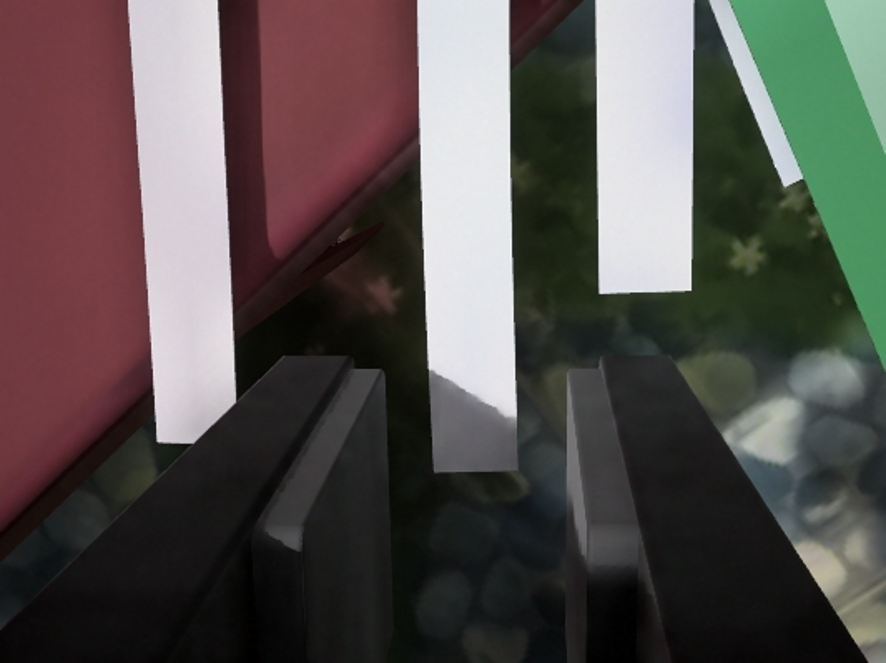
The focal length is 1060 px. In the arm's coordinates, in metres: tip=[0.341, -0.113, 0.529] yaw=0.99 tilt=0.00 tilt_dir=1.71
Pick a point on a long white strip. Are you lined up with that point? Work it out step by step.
Long white strip: at (173, 62)
Where the gripper would land: (520, 149)
Offset right in the image ≈ -0.028 m
Offset up in the image ≈ 0.041 m
Image right, in the arm's axes = (cos(yaw), sin(yaw)) = (cos(0.99), sin(0.99)) = (0.549, 0.836)
Image up, in the arm's axes = (-sin(yaw), cos(yaw)) = (-0.836, 0.549)
Move = offset right × image right + offset up × image up = -0.028 × (0.549, 0.836) + 0.041 × (-0.836, 0.549) = (-0.050, -0.001) m
New position = tip + move = (0.341, -0.113) + (-0.050, -0.001) = (0.291, -0.114) m
Length of the move = √((-0.050)² + (-0.001)²) = 0.050 m
Lined up (within 0.02 m)? 0.050 ≥ 0.02, so no
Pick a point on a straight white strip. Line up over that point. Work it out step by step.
Straight white strip: at (484, 318)
Where the gripper would land: (520, 149)
Offset right in the image ≈ 0.000 m
Offset up in the image ≈ 0.017 m (measured in the arm's xy plane; from this camera angle, the point appears below the landing spot)
Image right, in the arm's axes = (cos(yaw), sin(yaw)) = (cos(0.99), sin(0.99)) = (0.549, 0.836)
Image up, in the arm's axes = (-sin(yaw), cos(yaw)) = (-0.836, 0.549)
Move = offset right × image right + offset up × image up = 0.000 × (0.549, 0.836) + 0.017 × (-0.836, 0.549) = (-0.014, 0.009) m
New position = tip + move = (0.341, -0.113) + (-0.014, 0.009) = (0.327, -0.104) m
Length of the move = √((-0.014)² + 0.009²) = 0.017 m
Already lined up (within 0.02 m)? 0.017 < 0.02, so yes
